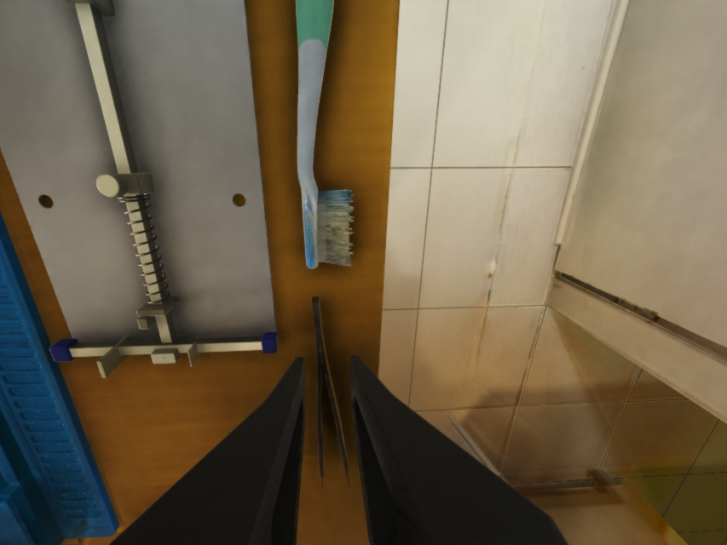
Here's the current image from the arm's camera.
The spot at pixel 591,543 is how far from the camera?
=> That's 1.093 meters.
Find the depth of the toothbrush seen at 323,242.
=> I'd say 0.096 meters.
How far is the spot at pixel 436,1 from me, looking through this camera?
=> Close to 0.693 meters.
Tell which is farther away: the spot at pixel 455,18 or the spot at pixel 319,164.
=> The spot at pixel 455,18 is the more distant one.
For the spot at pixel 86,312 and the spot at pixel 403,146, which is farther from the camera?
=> The spot at pixel 403,146.
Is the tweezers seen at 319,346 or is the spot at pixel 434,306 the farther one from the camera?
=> The spot at pixel 434,306, by depth.
